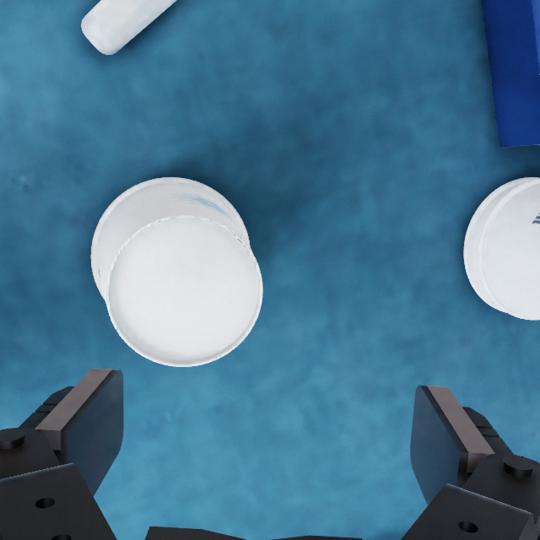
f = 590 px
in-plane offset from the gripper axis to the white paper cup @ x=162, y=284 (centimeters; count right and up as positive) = [-3.8, +2.1]
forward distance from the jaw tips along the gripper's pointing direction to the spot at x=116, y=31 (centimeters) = 11.6
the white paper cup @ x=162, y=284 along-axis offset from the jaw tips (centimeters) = 5.5
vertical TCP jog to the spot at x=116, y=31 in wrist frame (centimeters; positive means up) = +11.5
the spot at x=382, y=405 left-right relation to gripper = right
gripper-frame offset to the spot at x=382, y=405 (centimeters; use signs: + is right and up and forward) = [+5.7, -6.8, +16.2]
